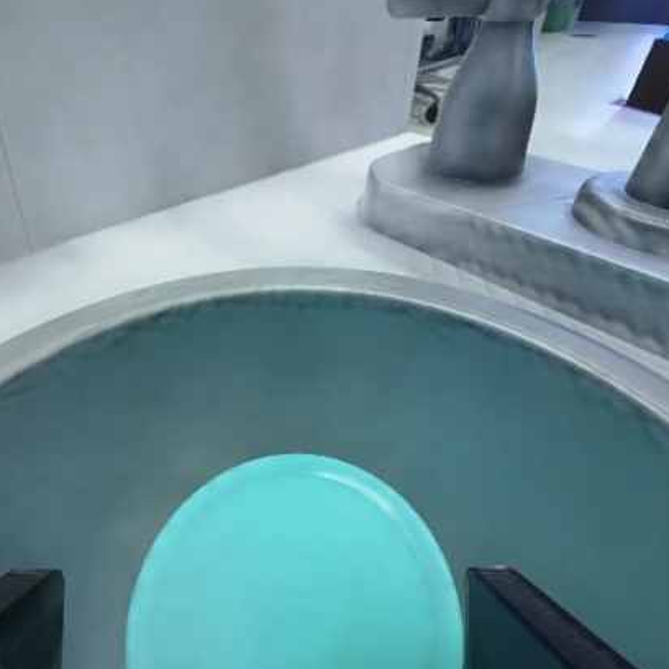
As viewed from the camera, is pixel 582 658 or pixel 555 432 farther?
pixel 555 432

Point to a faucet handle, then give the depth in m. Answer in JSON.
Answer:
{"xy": [484, 125], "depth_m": 0.124}

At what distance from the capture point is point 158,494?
0.355 feet

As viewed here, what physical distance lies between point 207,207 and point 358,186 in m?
0.059

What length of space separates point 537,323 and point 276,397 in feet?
0.221

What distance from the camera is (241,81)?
5.75 inches

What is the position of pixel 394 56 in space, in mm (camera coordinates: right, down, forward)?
(24, -123, 195)

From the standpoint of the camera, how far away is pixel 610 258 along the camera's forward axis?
10.1 centimetres

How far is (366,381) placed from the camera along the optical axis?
0.392ft

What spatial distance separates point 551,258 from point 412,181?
4.6 centimetres

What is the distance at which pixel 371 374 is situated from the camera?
0.119 metres

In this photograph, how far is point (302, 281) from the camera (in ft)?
0.360

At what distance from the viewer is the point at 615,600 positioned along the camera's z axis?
0.293ft

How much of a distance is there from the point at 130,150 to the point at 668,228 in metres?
0.142

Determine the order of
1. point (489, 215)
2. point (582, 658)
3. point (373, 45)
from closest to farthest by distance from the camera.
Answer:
point (582, 658), point (489, 215), point (373, 45)

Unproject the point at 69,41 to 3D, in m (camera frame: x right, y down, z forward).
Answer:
(-0.070, -0.076, 0.105)

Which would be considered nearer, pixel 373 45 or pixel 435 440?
pixel 435 440

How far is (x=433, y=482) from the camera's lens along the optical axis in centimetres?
11.7
